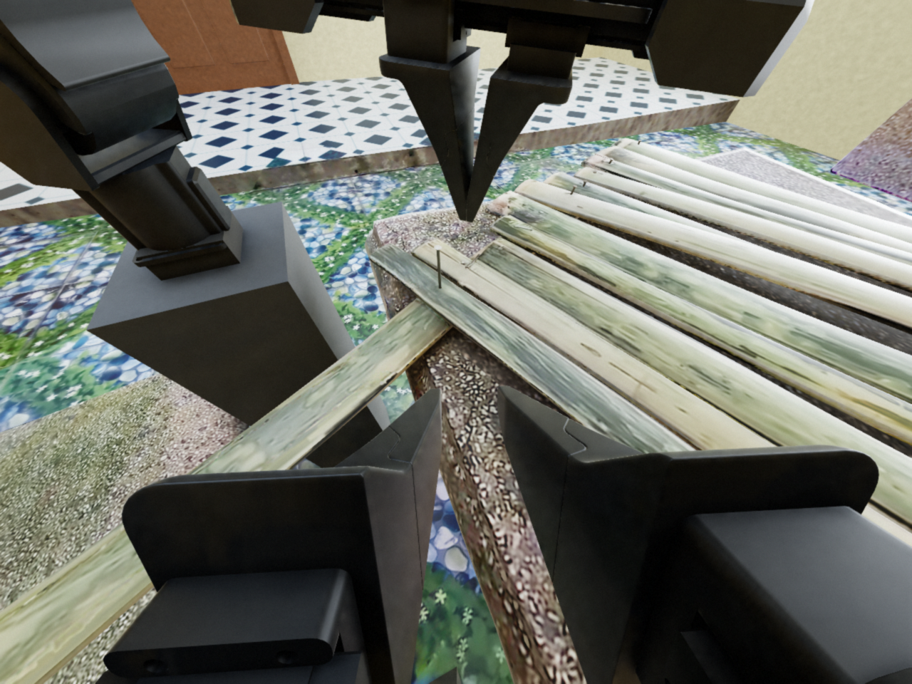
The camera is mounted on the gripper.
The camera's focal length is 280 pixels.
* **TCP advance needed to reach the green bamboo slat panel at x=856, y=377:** 3.5 cm
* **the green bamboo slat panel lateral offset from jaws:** right by 21.5 cm
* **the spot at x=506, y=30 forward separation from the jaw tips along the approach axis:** 4.1 cm
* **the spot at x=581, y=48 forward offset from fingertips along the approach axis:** 3.3 cm
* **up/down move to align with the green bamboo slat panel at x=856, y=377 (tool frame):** down by 1.1 cm
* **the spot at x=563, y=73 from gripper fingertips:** 12.7 cm
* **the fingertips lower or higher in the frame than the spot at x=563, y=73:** lower
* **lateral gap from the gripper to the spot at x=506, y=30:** right by 1.6 cm
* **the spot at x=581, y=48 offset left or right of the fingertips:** right by 4.2 cm
